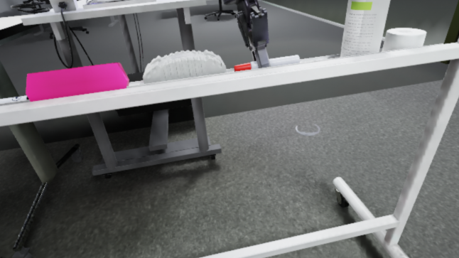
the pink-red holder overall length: 14.9 centimetres.
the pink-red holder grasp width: 4.2 centimetres.
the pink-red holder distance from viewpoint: 38.6 centimetres.
